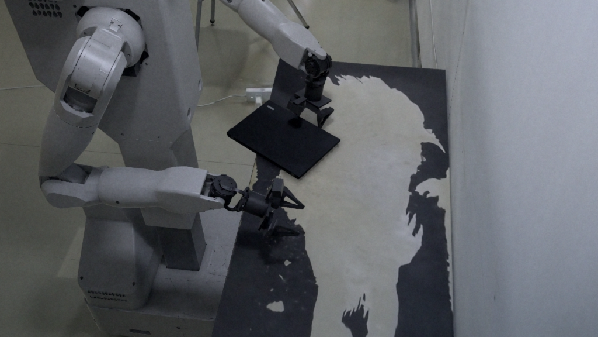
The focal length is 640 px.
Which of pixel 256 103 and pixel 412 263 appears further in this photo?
pixel 256 103

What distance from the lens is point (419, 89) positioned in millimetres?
2214

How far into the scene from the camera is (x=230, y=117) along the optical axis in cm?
319.7

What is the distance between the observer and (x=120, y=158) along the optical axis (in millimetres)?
3016

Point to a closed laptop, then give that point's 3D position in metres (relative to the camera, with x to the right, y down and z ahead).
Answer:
(307, 148), at (0.027, -0.064, 2.007)

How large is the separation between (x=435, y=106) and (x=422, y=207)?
445 millimetres

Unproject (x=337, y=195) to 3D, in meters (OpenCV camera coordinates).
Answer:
(0.114, 0.079, 1.901)

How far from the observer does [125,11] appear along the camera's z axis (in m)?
1.45

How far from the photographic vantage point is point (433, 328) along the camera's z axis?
5.252ft

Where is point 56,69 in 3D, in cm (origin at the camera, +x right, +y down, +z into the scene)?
(-61.1, -24.9, 160.4)

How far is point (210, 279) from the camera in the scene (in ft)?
7.41

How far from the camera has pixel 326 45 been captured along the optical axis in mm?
3582

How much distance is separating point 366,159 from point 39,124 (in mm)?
1932

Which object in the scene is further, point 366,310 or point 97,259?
point 97,259

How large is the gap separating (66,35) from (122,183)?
0.39 metres

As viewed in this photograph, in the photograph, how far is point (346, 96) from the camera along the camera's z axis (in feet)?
7.21

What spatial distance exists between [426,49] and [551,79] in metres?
2.13
